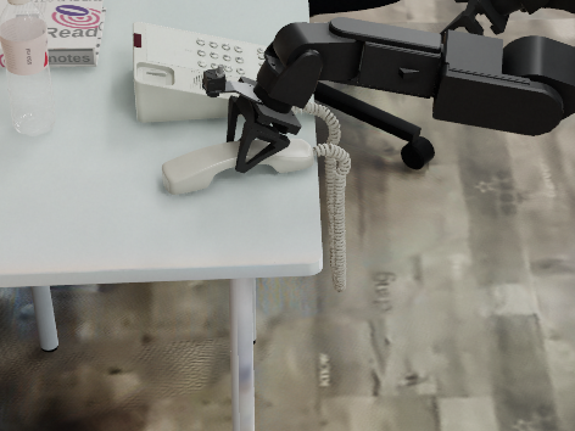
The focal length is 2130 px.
### Distance, the white telephone handset located at column 207, row 163 to pixel column 155, row 122?
18 cm

### Distance between the white coiled phone cord located at column 335, row 238 and the clear plastic water bottle located at column 26, row 50 please
51 cm

### Determine whether pixel column 84, row 330 is positioned farther from the camera than the white telephone handset located at column 207, row 163. Return a boolean.
true

### Find the distance between the clear plastic water bottle located at column 26, row 50 and the camera.
288 cm

### Which would the camera see as farther away: pixel column 33, row 356 or the white coiled phone cord located at column 335, row 238?
pixel column 33, row 356

### how about pixel column 155, row 122, is it farther than 490 cm from the camera
Return a boolean.
false

### Find the depth of pixel column 532, row 304.
385 cm

